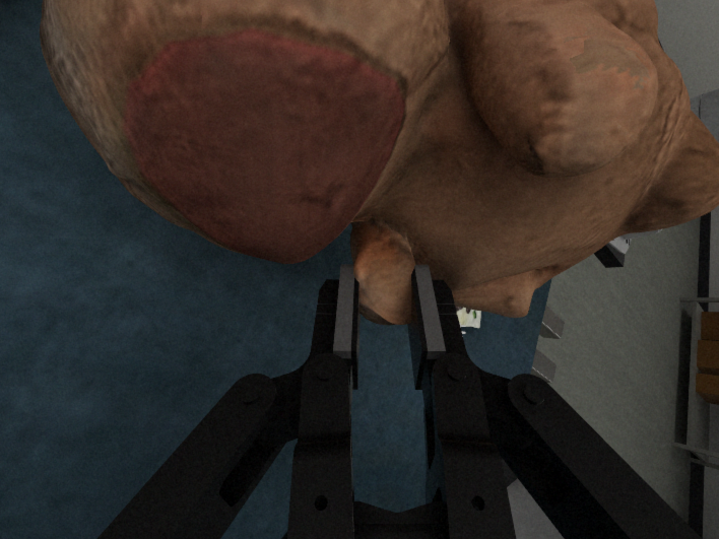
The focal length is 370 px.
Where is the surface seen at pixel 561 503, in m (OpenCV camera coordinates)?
(0.047, 0.054, 0.088)

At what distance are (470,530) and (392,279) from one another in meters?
0.069

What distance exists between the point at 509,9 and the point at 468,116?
0.025 meters

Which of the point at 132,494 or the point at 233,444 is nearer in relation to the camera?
the point at 233,444

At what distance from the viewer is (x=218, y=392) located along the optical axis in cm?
24.4

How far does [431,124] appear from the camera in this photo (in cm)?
10.1

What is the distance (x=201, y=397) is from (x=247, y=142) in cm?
21.1

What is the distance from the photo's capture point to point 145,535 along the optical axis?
0.074 meters

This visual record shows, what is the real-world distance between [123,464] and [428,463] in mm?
197

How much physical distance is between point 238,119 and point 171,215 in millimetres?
46

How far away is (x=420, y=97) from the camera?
3.55 inches

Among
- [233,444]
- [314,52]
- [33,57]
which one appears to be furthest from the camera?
[33,57]

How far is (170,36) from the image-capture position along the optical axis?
6.2 cm

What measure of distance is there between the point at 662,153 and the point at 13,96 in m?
0.290

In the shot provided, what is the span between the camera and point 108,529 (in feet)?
0.246

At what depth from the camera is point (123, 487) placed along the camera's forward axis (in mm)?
214

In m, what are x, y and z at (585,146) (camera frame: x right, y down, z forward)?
(0.044, -0.024, 0.068)

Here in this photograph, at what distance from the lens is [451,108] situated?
3.90 inches

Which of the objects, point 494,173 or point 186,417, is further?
point 186,417

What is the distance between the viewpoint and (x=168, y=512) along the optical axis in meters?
0.077

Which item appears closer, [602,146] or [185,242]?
[602,146]

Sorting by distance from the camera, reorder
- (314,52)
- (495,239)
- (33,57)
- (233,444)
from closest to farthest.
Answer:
1. (314,52)
2. (233,444)
3. (495,239)
4. (33,57)

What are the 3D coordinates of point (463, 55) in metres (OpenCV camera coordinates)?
(0.028, -0.058, 0.094)
